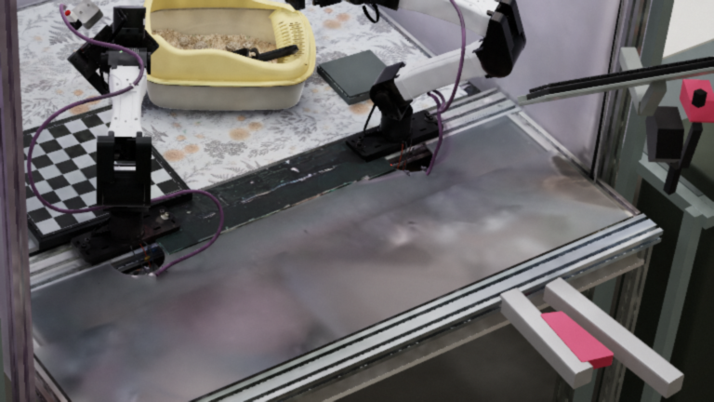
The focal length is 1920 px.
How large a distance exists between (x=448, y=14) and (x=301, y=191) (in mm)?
443

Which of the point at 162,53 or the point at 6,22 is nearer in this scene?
the point at 6,22

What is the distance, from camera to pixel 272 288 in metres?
3.473

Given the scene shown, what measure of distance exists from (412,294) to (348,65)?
0.680m

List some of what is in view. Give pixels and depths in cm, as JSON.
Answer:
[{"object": "grey square plate", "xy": [359, 83], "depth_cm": 393.6}, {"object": "black slotted litter scoop", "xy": [271, 55], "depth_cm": 385.9}]

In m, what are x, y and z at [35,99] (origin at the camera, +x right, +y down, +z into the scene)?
(-0.645, -0.204, 3.853)

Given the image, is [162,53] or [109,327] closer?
[109,327]

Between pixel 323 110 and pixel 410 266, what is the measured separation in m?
0.491

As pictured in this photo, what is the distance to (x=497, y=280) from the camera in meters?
3.548

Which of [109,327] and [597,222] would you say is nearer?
[109,327]

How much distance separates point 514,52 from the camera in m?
3.590

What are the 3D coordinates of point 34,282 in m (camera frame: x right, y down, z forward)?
(-0.578, 0.146, 3.442)

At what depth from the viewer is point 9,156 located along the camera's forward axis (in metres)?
2.875

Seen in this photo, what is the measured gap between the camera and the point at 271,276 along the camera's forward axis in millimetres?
3496

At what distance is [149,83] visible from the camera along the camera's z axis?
381.2 centimetres

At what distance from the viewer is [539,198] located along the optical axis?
3.729m

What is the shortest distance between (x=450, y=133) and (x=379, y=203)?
27.6 cm

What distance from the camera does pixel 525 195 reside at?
3.733 m
